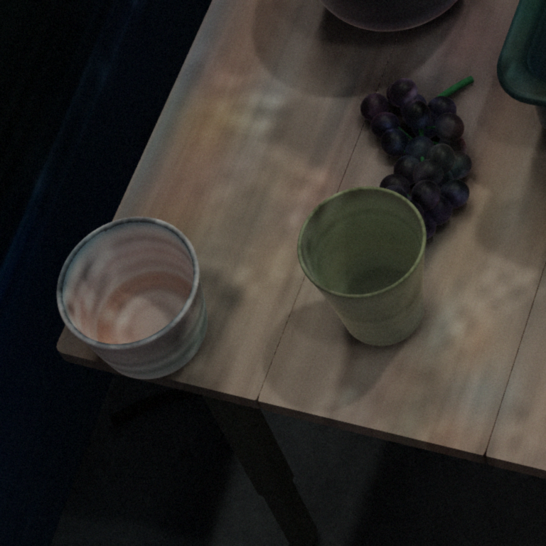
Operator: Depth-wise, which is further back, the light green cup at (x=384, y=301) or pixel (x=244, y=414)?
Robot: Pixel (x=244, y=414).
Operator: Depth-wise, which is further back, pixel (x=189, y=111) or pixel (x=427, y=429)?
Robot: Pixel (x=189, y=111).
Operator: Find the depth of the white cup at (x=148, y=323). A rough figure will do.
Robot: That's 108 cm.
Operator: What is the direct line distance between pixel (x=73, y=323) and the light green cup at (x=384, y=301)? A rough figure will do.
Robot: About 20 cm.
Operator: What distance separates pixel (x=73, y=323) from the camera? A rough figure will do.
Robot: 103 cm from the camera.
